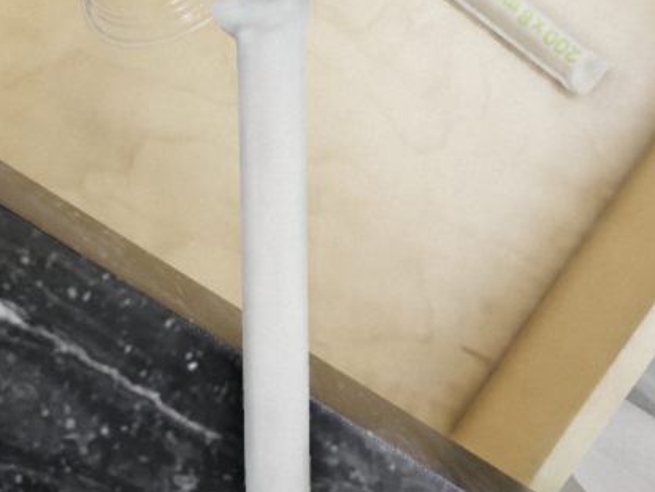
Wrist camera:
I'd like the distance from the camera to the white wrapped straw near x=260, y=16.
The white wrapped straw near x=260, y=16 appears at a camera distance of 157 mm.
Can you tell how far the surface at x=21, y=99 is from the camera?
The surface at x=21, y=99 is at a depth of 308 mm.
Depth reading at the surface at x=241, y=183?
The distance from the camera to the surface at x=241, y=183 comes out to 161 mm.
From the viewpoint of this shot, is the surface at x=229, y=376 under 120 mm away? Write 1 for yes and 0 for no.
0
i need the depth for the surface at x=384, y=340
The camera sees the surface at x=384, y=340 at a depth of 336 mm.
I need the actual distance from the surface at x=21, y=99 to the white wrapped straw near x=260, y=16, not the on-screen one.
The segment joining the surface at x=21, y=99 and the white wrapped straw near x=260, y=16 has a length of 203 mm.
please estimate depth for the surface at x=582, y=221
From the viewpoint of this photo, the surface at x=582, y=221 is 330 mm away.
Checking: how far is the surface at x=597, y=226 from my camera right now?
Along the camera's viewing axis, the surface at x=597, y=226 is 328 mm out.
